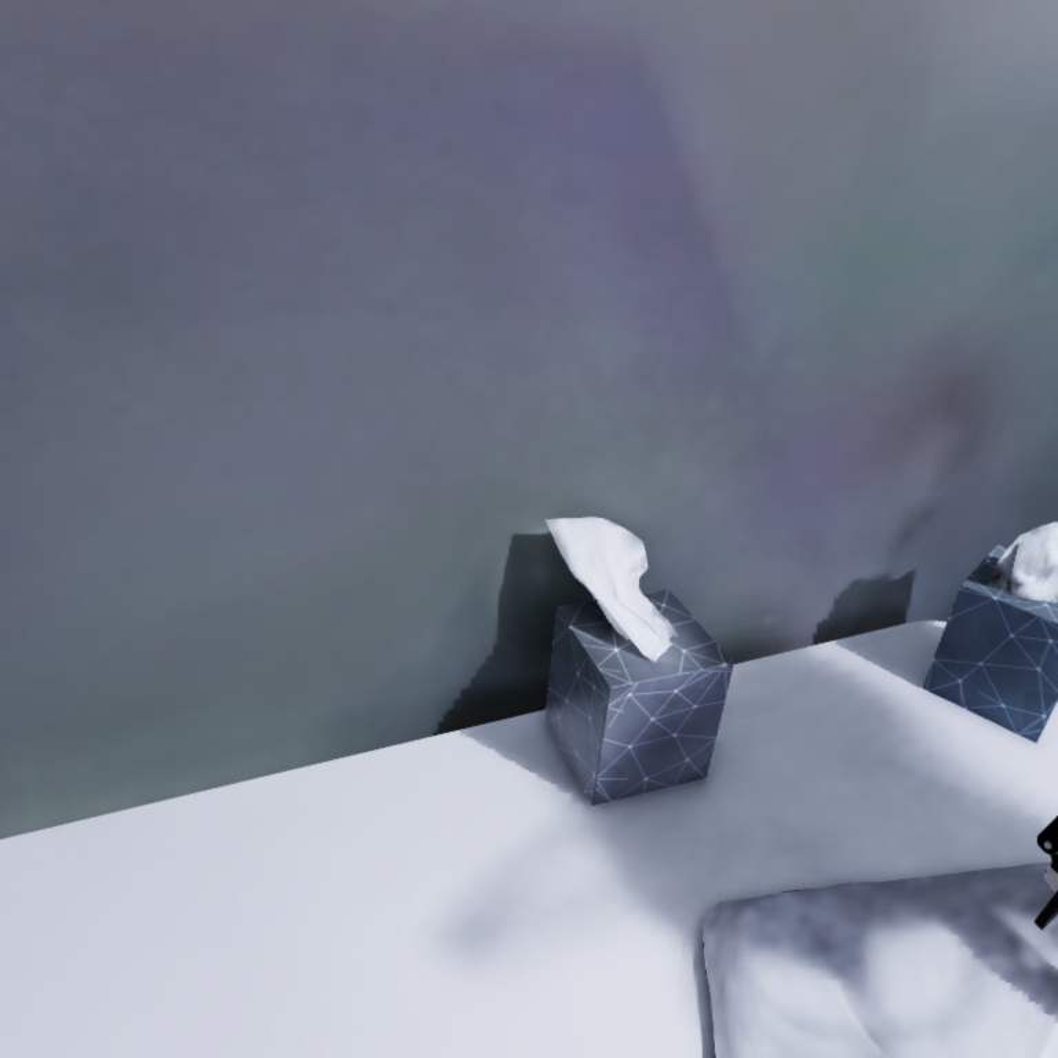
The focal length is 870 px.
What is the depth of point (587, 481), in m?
0.72
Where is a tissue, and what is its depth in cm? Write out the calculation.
Location: (608, 543)
Edges: (577, 518), (669, 638)
Size in pixels = √((669 - 577)² + (638 - 518)²) = 151 px
Actual size ≈ 12.3 cm
Depth = focal length · actual size / size in pixels = 870 · 12.3 / 151 = 70.9 cm
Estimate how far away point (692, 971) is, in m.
0.58
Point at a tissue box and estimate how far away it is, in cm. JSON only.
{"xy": [666, 723], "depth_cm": 68.2}
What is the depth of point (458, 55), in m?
0.52
